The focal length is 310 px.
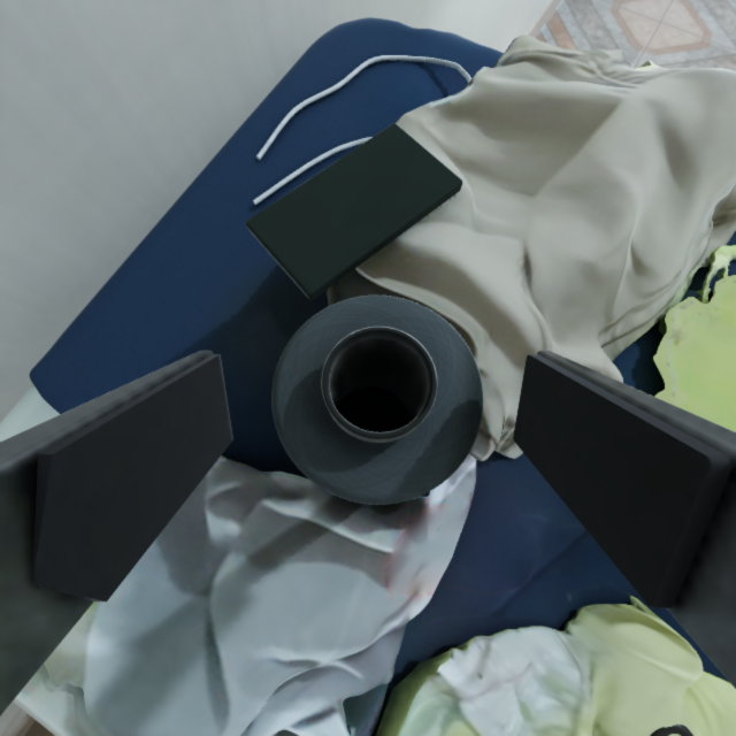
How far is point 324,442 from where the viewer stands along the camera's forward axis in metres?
0.10

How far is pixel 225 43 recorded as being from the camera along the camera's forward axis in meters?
0.34

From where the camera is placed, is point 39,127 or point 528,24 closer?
point 39,127

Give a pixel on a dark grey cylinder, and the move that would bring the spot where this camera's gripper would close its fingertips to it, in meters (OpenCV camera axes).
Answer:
[338, 350], offset (-0.011, -0.015, -0.002)

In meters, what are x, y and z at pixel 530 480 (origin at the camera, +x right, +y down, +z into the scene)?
(0.124, 0.085, 0.238)

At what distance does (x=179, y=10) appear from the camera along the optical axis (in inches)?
11.48

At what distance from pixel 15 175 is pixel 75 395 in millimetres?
188

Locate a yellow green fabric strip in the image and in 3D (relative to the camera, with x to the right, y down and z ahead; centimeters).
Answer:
(721, 254), at (31.7, -10.1, 28.0)

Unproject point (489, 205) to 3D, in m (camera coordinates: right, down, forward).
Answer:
(0.084, -0.113, 0.218)

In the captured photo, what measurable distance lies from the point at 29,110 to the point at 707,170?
0.51 meters

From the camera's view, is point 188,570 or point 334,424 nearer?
point 334,424

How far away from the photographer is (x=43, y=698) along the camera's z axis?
0.20 metres

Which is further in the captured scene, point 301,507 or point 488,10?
point 488,10

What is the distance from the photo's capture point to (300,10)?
395 mm

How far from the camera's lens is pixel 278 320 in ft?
0.89

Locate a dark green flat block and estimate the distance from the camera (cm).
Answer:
[307, 219], 17.8 cm

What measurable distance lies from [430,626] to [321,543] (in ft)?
0.36

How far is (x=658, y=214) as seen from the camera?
0.23 m

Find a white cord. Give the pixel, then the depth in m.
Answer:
(419,59), 0.350 m

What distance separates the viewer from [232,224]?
0.30 meters

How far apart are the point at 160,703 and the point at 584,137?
0.44 m
